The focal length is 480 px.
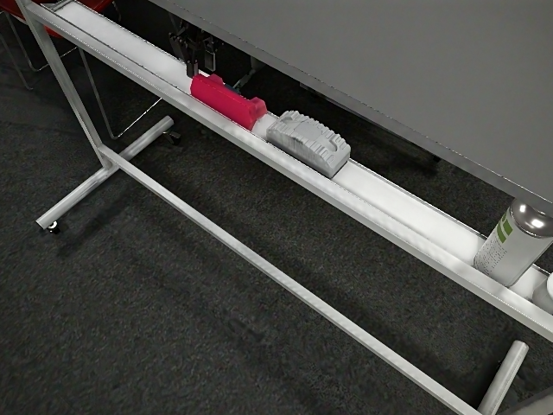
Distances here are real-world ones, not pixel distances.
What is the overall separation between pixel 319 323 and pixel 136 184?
0.77 meters

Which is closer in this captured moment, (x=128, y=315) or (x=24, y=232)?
(x=128, y=315)

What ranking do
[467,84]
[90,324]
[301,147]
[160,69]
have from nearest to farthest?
[467,84]
[301,147]
[160,69]
[90,324]

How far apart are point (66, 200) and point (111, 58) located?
67.2 cm

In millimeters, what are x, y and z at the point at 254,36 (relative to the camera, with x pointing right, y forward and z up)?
(-29, 635, 225)

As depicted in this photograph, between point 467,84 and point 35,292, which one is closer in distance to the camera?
point 467,84

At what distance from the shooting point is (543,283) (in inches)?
25.68

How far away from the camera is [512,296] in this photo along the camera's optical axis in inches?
25.78

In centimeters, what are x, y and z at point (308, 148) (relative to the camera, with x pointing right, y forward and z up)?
(5.2, 77.8, 9.6)

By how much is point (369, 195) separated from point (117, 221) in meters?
1.02

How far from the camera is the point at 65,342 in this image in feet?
4.42

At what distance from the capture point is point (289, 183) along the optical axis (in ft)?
5.29

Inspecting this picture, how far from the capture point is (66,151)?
1729 millimetres

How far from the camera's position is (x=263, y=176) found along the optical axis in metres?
1.63

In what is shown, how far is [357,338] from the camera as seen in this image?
111.6cm

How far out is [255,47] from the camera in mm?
650

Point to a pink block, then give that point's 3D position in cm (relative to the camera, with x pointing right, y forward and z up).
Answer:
(224, 96), at (-9.1, 84.1, 19.4)

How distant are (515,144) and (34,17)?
1024mm
